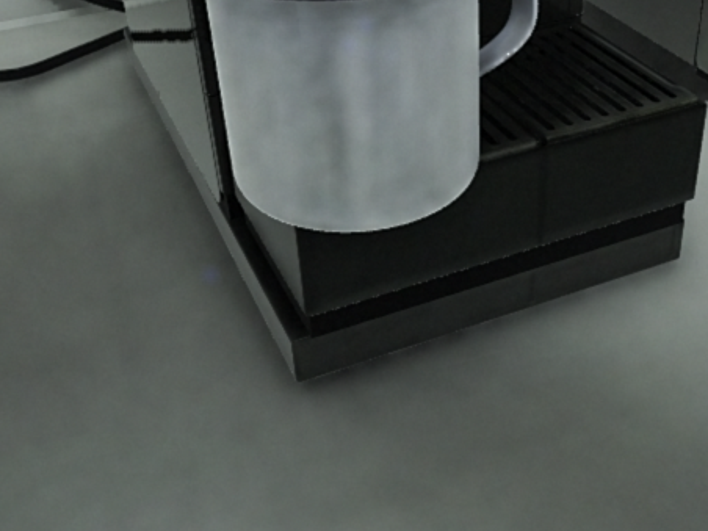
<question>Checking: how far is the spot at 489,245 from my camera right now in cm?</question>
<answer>35.7 centimetres</answer>
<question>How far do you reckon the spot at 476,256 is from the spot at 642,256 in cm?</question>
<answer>8.4 centimetres</answer>
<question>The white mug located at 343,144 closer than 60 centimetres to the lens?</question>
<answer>yes</answer>
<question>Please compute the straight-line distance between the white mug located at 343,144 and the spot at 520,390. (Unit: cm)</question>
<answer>12.5 centimetres</answer>
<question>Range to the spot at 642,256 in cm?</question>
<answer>40.0 centimetres</answer>
